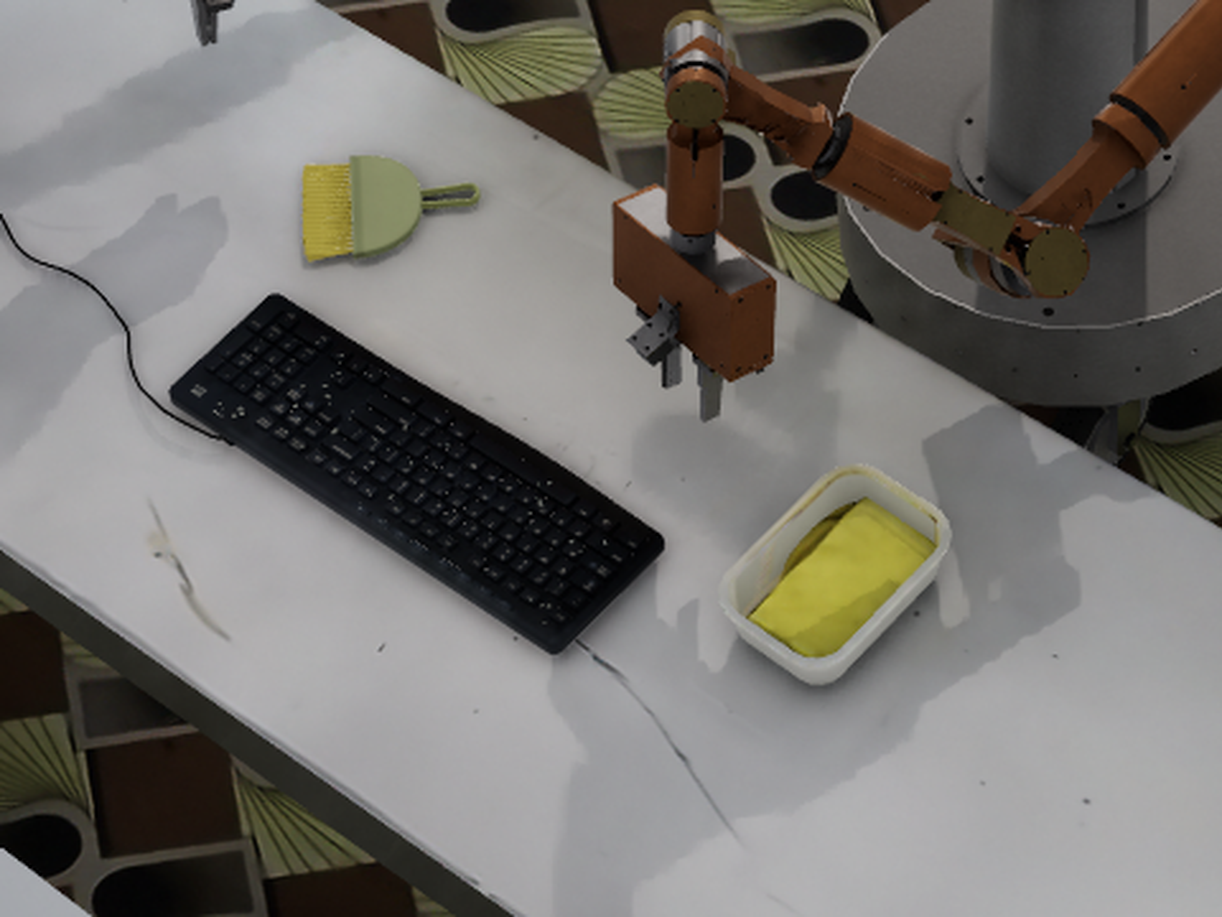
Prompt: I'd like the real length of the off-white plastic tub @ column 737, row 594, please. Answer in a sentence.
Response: That's around 18 centimeters.

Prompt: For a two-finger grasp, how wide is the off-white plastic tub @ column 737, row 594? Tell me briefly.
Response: Probably around 12 centimeters.

